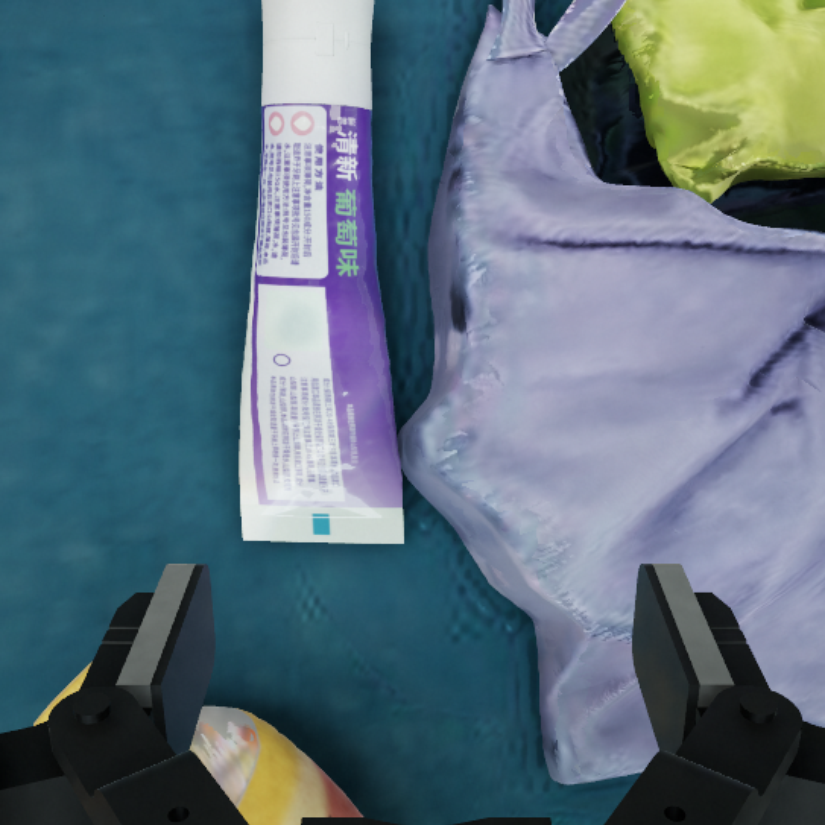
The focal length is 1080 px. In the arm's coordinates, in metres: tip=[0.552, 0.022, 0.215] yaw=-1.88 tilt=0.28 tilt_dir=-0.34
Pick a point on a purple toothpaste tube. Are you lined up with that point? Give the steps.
Purple toothpaste tube: pixel (324, 470)
Where the gripper would land: (418, 472)
Offset right in the image ≈ -0.028 m
Offset up in the image ≈ 0.000 m
Image right, in the arm's axes = (cos(yaw), sin(yaw)) = (cos(-1.88), sin(-1.88)) = (-0.304, -0.953)
Image up, in the arm's axes = (-sin(yaw), cos(yaw)) = (0.953, -0.304)
Move = offset right * image right + offset up * image up = -0.028 * (-0.304, -0.953) + 0.000 * (0.953, -0.304) = (0.009, 0.027) m
Goal = tip + move = (0.552, 0.022) + (0.009, 0.027) = (0.561, 0.049) m
Length of the move = sqrt(0.009^2 + 0.027^2) = 0.028 m
Lined up (within 0.02 m)? 0.028 >= 0.02, so no
